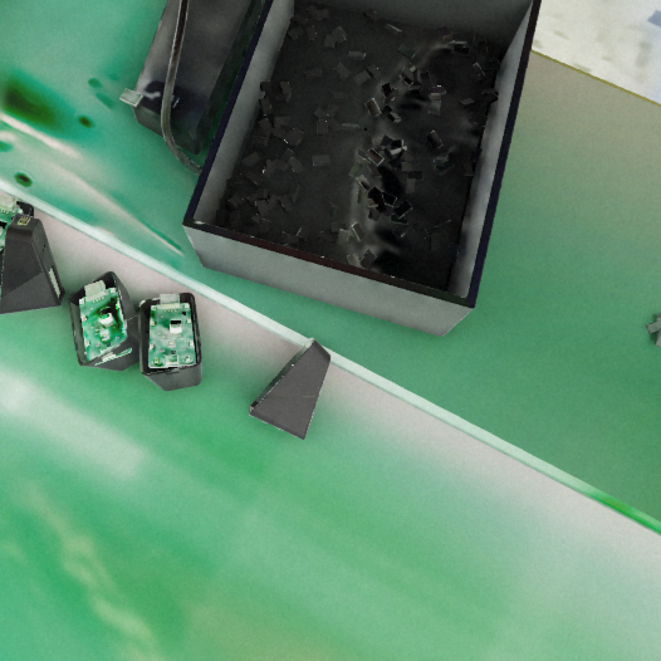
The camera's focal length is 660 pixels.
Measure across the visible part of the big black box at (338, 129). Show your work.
Physical size: about 18.0 cm
Opposite edges: (226, 105), (505, 167)
Size in the image = sqrt((505 - 226)^2 + (167 - 105)^2) = 286 px
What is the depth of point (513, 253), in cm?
48.3
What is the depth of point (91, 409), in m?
0.469
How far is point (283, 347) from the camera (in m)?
0.477
